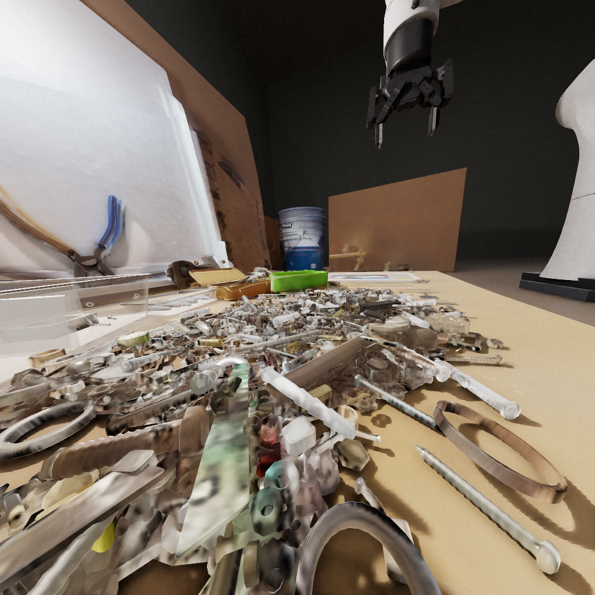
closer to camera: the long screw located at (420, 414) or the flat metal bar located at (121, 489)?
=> the flat metal bar
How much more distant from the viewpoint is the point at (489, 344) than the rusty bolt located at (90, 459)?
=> 82 mm
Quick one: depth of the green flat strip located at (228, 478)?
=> 39 mm
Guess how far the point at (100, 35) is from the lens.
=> 434 mm
